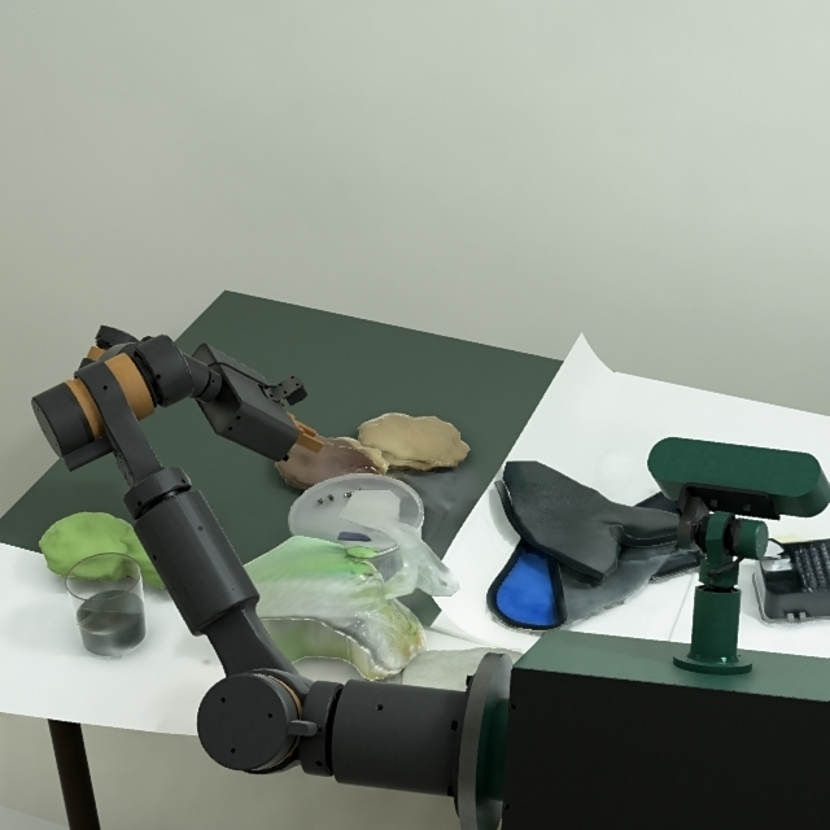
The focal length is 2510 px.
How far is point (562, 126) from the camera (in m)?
3.203
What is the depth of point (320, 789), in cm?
377.9
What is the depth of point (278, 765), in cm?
222.1
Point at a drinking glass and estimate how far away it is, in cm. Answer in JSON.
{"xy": [99, 617], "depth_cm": 277.9}
